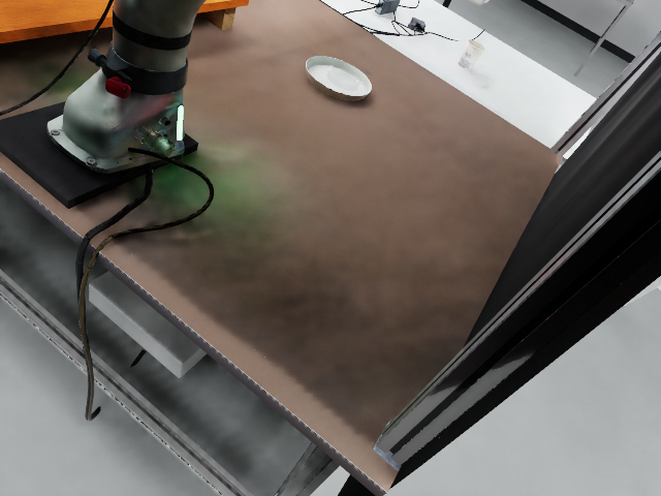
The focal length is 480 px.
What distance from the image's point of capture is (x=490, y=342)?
0.441 m

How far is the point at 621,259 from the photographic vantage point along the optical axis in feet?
1.125

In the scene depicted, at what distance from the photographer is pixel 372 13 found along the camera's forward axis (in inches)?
68.31

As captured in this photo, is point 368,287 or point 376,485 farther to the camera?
point 368,287

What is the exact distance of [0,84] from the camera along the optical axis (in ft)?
2.735

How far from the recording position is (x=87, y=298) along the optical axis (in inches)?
55.40

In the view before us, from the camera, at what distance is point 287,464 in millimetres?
1286

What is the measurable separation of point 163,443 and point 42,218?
880mm

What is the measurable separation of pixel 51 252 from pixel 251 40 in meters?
0.882

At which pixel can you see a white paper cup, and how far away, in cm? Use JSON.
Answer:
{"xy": [469, 59], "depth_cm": 165.3}

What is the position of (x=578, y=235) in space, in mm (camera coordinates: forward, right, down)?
(381, 198, -10)

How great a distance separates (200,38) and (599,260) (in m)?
1.109

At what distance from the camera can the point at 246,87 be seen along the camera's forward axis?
1.102 metres

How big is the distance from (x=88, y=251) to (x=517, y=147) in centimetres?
117.4

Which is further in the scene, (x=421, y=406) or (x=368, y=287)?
(x=368, y=287)

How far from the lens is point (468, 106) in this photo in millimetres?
1461

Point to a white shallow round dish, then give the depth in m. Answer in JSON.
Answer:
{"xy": [314, 73], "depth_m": 1.255}

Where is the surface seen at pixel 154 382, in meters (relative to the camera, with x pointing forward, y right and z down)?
(1.309, -0.483, 0.370)

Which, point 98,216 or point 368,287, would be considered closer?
point 98,216
